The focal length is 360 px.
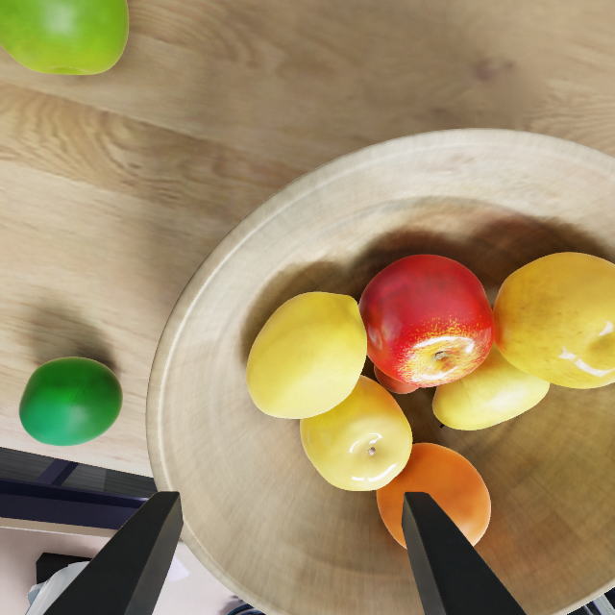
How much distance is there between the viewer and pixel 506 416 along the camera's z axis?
23.7 cm

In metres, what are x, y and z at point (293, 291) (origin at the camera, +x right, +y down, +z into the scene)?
(-0.009, -0.010, 0.236)

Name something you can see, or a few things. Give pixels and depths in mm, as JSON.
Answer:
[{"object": "green lime", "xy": [68, 388], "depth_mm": 246}, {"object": "yellow lemon", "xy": [301, 357], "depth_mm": 191}, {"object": "red apple", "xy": [415, 322], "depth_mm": 195}]

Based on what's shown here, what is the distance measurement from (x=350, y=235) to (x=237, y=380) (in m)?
0.119

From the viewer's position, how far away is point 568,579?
235mm

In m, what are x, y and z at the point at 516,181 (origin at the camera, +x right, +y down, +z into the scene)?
(0.101, -0.061, 0.174)

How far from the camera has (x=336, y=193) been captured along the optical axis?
168 millimetres

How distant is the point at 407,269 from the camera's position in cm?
21.1

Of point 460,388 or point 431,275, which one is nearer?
point 431,275

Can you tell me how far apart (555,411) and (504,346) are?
0.353 feet

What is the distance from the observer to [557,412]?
26.1 centimetres

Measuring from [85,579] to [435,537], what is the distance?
99 mm

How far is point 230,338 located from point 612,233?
8.40 inches

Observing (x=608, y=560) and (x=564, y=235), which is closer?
(x=564, y=235)

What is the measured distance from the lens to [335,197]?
0.172m

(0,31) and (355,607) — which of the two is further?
(355,607)

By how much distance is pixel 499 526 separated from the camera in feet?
0.882

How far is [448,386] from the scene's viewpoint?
0.251m
